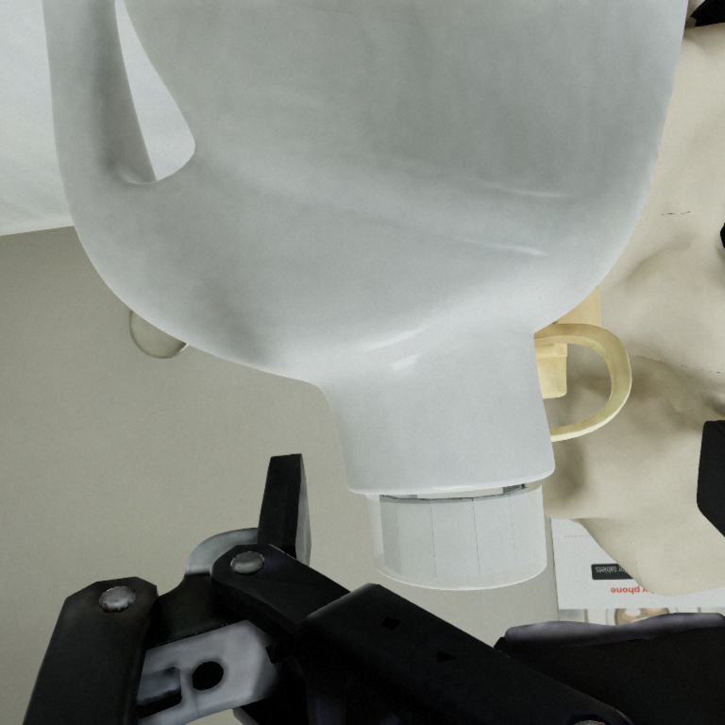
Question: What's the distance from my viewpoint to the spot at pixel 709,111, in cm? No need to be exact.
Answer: 31

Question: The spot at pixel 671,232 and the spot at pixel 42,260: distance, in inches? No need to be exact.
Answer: 38

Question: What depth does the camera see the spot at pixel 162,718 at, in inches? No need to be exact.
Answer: 4

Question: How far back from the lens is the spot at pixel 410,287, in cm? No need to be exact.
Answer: 17

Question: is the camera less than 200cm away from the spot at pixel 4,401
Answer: yes

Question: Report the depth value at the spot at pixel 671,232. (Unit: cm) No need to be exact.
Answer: 36

